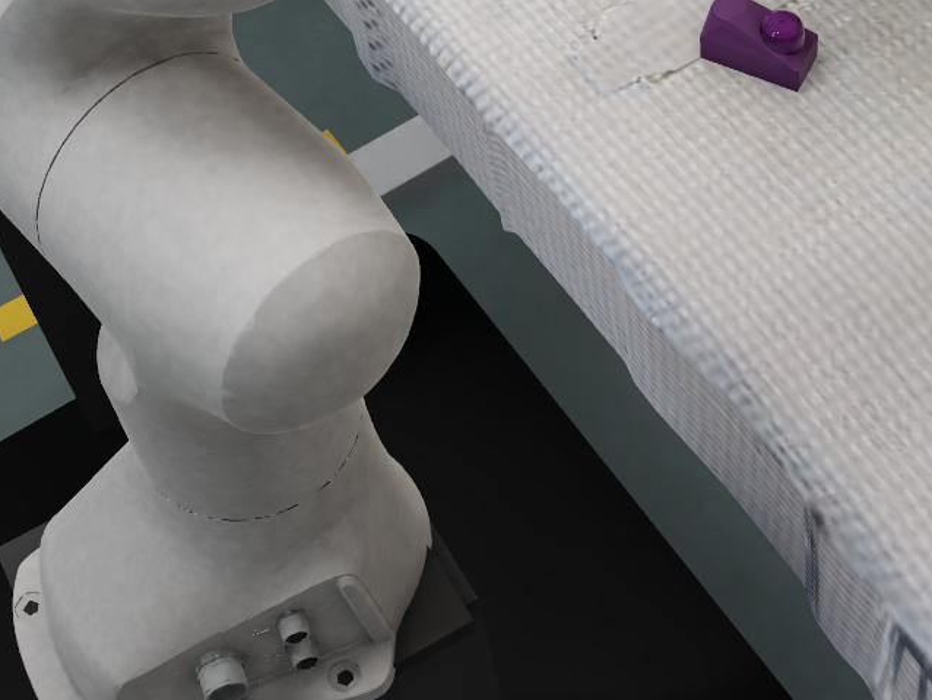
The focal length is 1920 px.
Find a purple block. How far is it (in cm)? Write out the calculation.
Location: (773, 60)
Endpoints: (705, 20), (814, 59)
Apparent size = √((814 - 705)² + (59 - 20)²) = 116 px
Actual size ≈ 7.0 cm
Distance from the camera = focal length × actual size / apparent size = 1920 × 7.0 / 116 = 115.9 cm
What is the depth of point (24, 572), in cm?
102.7
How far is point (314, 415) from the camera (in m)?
0.699
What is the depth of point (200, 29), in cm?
74.8
